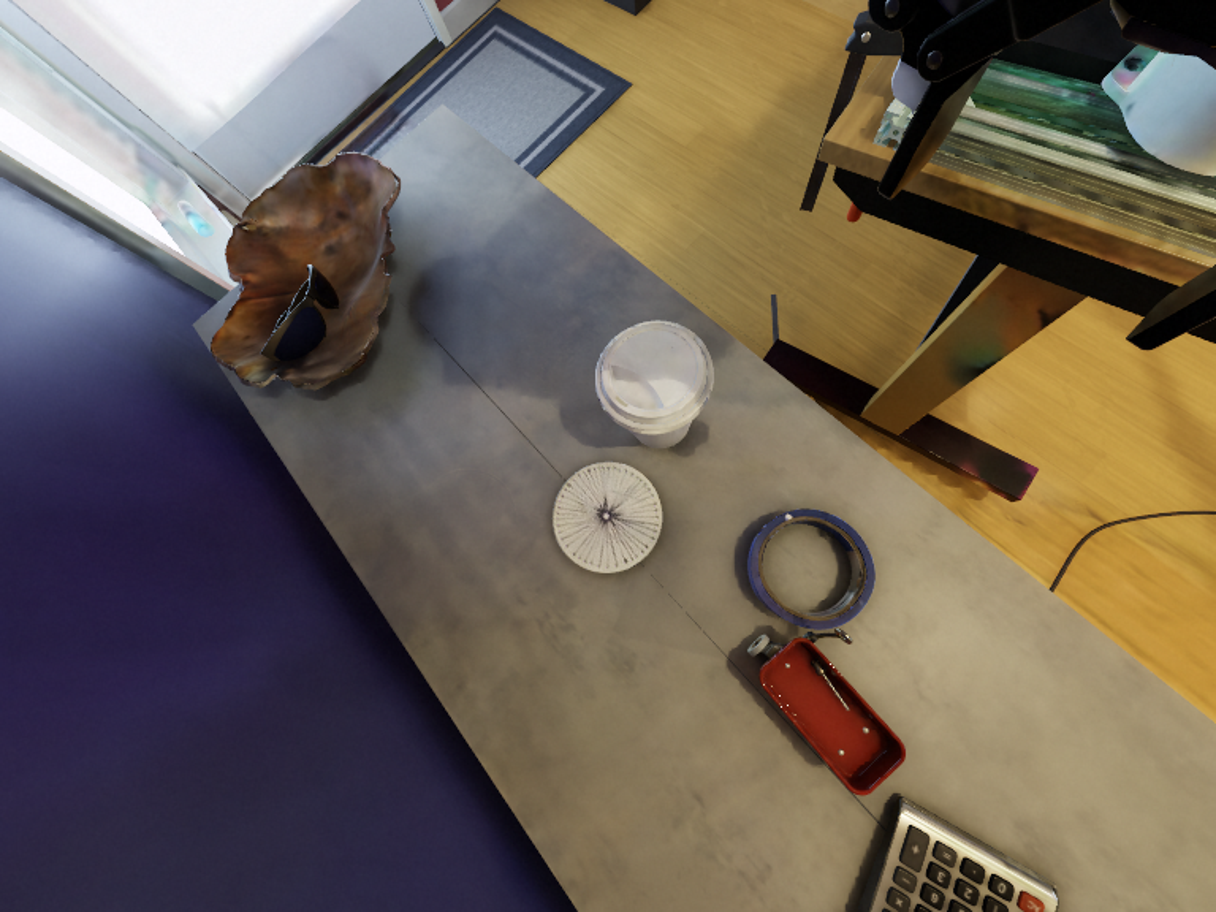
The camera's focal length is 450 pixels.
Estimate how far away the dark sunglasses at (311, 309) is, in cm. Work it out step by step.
True size: about 10.6 cm
Opposite edges: (284, 360), (327, 280)
Size in the image = sqrt((327 - 284)^2 + (360 - 280)^2) = 91 px
Distance = focal length * true size / size in the image = 450 * 10.6 / 91 = 52.4 cm
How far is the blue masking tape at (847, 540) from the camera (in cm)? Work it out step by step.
True size: about 9.6 cm
Opposite edges: (770, 611), (853, 528)
Size in the image = sqrt((853 - 770)^2 + (611 - 528)^2) = 117 px
Distance = focal length * true size / size in the image = 450 * 9.6 / 117 = 36.9 cm
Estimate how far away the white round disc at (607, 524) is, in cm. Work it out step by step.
True size: about 10.3 cm
Opposite edges: (607, 462), (607, 572)
Size in the image = 572 - 462 = 110 px
Distance = focal length * true size / size in the image = 450 * 10.3 / 110 = 42.1 cm
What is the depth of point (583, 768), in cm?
37.8
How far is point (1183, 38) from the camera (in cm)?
9.4
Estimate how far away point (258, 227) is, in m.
0.561
